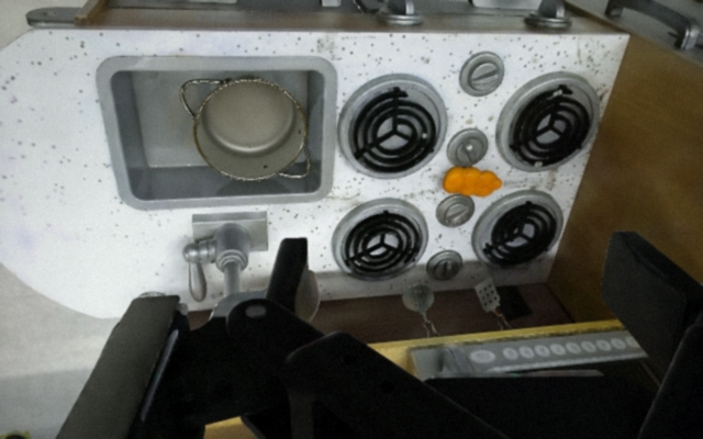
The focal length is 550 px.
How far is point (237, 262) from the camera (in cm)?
64.3
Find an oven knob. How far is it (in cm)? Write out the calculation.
Position in the image: (547, 13)
Edges: (530, 10), (564, 10)
Size in the image = 564 - 530 = 34 px
True size ≈ 4.4 cm
Depth = focal length · true size / size in the image = 550 · 4.4 / 34 = 71.2 cm
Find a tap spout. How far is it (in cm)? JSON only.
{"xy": [233, 286], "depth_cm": 60.7}
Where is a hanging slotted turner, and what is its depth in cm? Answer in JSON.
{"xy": [488, 291], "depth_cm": 74.5}
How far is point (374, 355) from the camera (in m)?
0.091
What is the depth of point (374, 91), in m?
0.625
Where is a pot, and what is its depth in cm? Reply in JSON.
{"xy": [227, 136], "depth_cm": 70.6}
